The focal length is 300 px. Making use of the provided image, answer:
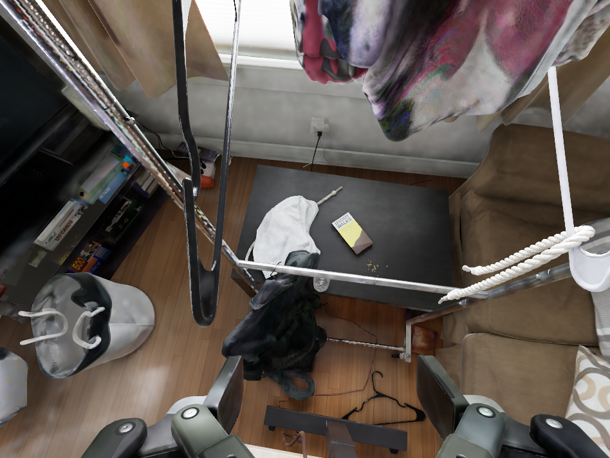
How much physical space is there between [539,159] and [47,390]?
95.56 inches

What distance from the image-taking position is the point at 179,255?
176.4 cm

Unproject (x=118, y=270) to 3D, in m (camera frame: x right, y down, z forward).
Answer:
(-1.053, 0.232, 1.738)

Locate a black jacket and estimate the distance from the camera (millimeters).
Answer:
(284, 324), 1414 millimeters

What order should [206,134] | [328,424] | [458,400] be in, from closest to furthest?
1. [458,400]
2. [328,424]
3. [206,134]

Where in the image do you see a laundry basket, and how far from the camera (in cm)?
(73, 305), 151.2 cm

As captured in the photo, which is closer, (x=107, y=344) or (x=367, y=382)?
(x=107, y=344)

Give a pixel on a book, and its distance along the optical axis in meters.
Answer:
[358, 245], 1.264 meters

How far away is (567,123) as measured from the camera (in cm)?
144.5

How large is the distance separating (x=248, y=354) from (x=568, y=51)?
41.31 inches

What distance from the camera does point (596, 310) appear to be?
3.736 ft

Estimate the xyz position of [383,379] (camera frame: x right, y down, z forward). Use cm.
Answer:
(39.0, 74.9, 149.6)

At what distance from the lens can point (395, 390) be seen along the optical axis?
1476mm

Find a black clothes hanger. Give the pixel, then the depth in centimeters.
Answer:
(191, 189), 20.6 centimeters

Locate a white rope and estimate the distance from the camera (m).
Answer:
(563, 243), 0.306 m

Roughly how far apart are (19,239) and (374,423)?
171.3 cm

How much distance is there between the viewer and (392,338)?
1.567 meters

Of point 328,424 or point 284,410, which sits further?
point 284,410

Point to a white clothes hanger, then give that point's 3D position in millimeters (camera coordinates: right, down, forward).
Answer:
(603, 266), at (289, 36, 285)

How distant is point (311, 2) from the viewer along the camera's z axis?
0.622 ft

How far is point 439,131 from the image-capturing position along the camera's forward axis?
1603 mm

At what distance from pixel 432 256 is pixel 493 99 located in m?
1.174

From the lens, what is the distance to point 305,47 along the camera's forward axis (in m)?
0.211
